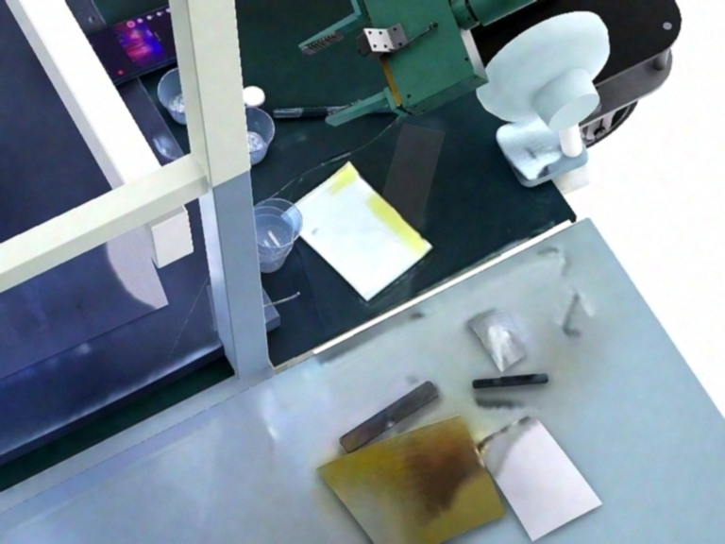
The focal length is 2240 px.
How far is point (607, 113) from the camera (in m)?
3.224
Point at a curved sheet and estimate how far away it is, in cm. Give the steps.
Location: (507, 337)
Edges: (485, 314), (516, 361)
Size in the image = sqrt((516 - 485)^2 + (361 - 314)^2) = 56 px
Actual size ≈ 6.7 cm
Distance from the camera = focal length * actual size / size in the image = 2240 * 6.7 / 56 = 268.0 cm
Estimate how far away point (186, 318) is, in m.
2.531
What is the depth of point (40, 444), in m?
2.486
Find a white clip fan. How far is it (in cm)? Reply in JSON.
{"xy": [538, 69], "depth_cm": 248.0}
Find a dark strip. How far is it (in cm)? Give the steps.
Location: (352, 440)
Edges: (342, 447), (435, 387)
Size in the image = sqrt((435 - 342)^2 + (447 - 387)^2) = 111 px
Actual size ≈ 12.6 cm
Distance from the camera = focal length * actual size / size in the image = 2240 * 12.6 / 111 = 254.3 cm
